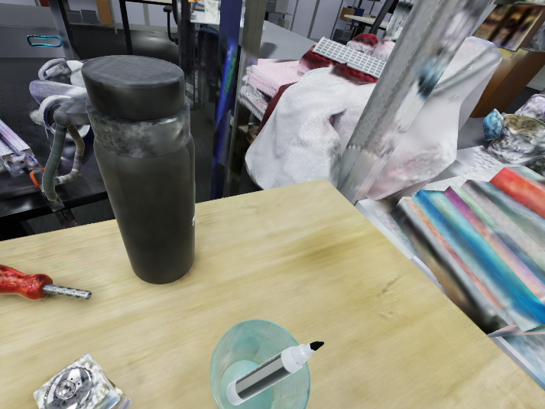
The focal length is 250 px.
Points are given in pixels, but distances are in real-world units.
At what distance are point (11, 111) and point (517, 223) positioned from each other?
100.5cm

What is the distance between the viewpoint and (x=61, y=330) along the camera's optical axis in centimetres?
22.6

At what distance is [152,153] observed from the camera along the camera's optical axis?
0.172 m

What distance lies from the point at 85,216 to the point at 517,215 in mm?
1582

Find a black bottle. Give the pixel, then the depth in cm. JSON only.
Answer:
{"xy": [145, 187], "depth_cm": 18.4}

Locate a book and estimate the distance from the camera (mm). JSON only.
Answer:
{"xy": [497, 282], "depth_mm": 404}

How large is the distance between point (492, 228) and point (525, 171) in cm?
15.6

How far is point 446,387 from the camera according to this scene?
0.293 meters

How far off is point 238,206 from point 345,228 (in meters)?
0.188

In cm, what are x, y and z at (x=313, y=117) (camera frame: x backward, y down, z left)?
(-57.0, -19.4, -7.8)

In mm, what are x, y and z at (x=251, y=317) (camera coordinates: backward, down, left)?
(-290, 135, 30)

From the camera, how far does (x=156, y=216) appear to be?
20.8 centimetres

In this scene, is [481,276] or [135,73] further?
[481,276]

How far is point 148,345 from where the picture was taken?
0.784 ft

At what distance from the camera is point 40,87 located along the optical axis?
48.1 centimetres

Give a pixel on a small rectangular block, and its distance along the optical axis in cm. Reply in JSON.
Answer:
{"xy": [102, 405], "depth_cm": 15.2}

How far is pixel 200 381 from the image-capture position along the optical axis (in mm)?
231

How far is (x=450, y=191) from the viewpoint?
1.746 ft

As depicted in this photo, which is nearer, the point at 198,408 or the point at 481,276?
the point at 198,408

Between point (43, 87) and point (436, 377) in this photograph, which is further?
point (43, 87)
